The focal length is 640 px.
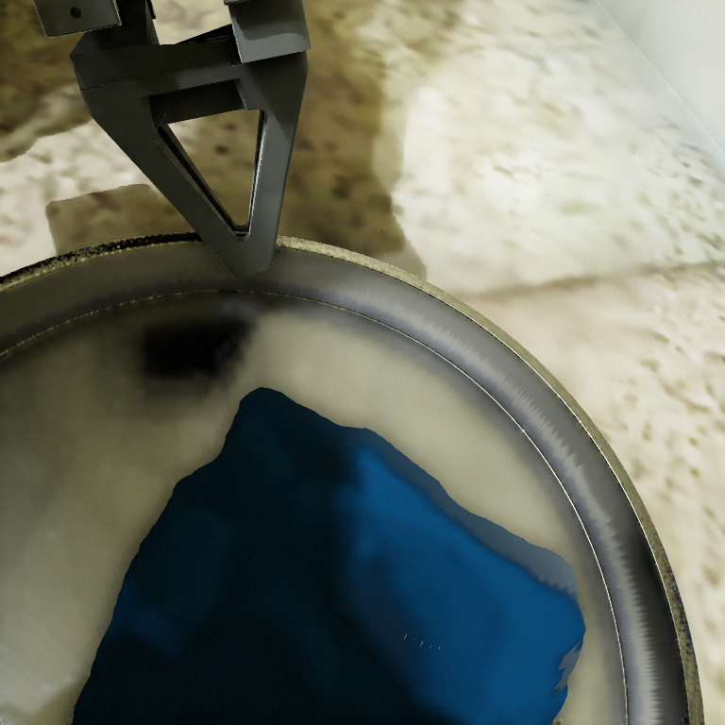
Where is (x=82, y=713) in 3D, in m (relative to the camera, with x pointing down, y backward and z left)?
(0.093, -0.169, 0.074)

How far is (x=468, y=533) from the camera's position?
0.217m

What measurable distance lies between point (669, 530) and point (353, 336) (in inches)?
6.39

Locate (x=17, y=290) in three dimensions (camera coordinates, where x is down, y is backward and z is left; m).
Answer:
(-0.024, -0.210, 0.114)

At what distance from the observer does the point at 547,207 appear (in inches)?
14.43

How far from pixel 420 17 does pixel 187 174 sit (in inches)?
11.96

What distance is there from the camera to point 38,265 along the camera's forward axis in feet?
0.701

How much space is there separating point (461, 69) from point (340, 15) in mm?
87

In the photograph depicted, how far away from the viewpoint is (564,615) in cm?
20.8

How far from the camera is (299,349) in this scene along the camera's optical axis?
249mm

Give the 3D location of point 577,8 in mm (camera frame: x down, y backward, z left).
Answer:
(-279, -502, -170)

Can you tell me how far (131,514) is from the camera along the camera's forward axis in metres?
0.203

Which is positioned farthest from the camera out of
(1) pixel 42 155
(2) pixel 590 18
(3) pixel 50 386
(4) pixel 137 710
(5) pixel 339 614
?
(2) pixel 590 18

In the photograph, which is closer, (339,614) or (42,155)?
(339,614)

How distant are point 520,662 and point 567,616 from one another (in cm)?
2.4

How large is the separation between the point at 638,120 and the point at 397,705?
0.403 metres

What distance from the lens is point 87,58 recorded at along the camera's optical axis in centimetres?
18.0

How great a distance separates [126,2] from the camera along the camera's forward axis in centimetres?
22.6

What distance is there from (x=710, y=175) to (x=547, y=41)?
0.154 metres

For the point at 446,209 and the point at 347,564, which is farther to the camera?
the point at 446,209

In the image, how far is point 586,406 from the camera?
30.1 cm

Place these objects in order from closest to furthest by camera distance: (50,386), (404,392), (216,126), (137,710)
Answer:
1. (137,710)
2. (50,386)
3. (404,392)
4. (216,126)

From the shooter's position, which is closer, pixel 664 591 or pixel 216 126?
pixel 664 591
